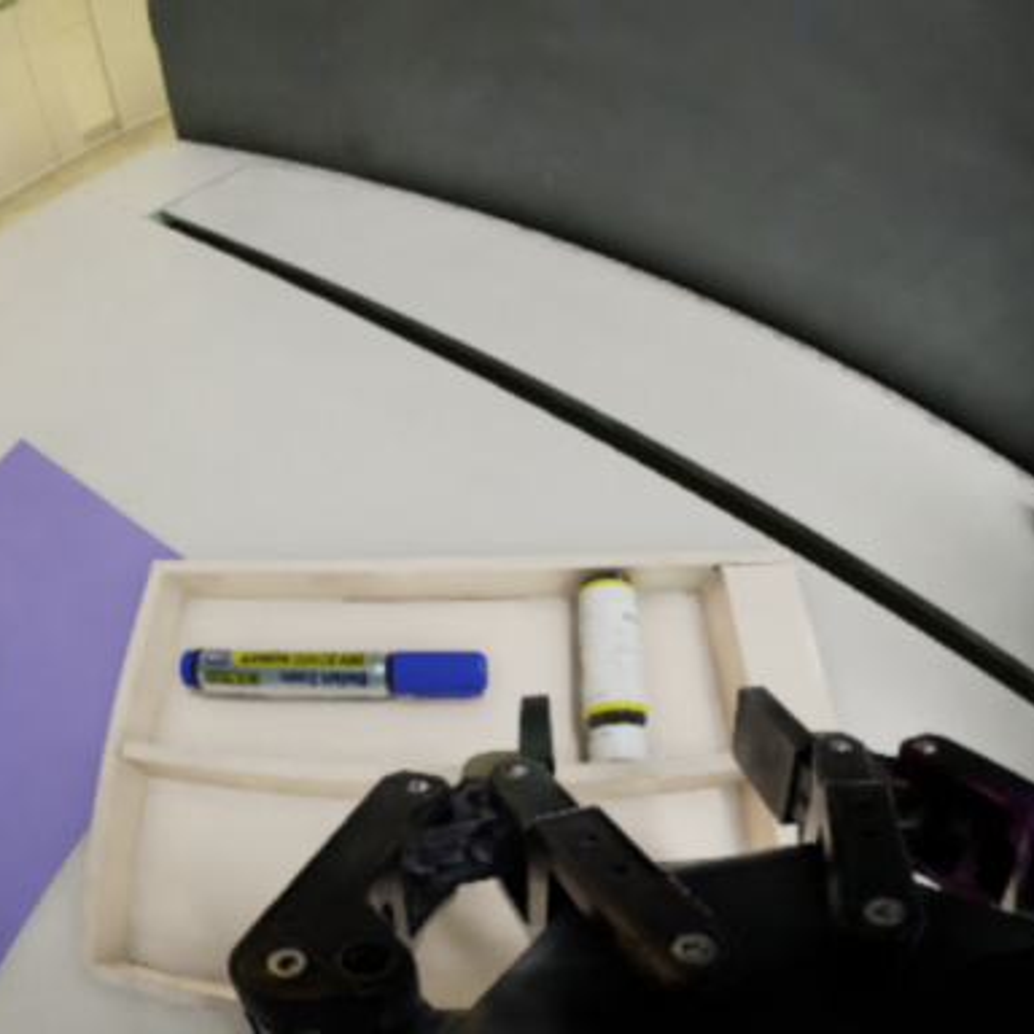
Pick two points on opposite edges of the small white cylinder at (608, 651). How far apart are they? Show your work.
True span ≈ 2.3 cm
Edges: (581, 654), (640, 649)
Span in the image = √((640 - 581)² + (654 - 649)²) = 59 px
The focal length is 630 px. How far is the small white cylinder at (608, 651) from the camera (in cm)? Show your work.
Distance = focal length × true span / span in the image = 630 × 2.3 / 59 = 24.6 cm
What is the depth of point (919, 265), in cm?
31.2
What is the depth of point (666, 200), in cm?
39.9
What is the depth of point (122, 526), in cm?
29.4
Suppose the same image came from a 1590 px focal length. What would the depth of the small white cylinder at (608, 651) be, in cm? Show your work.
Distance = focal length × true span / span in the image = 1590 × 2.3 / 59 = 62.0 cm
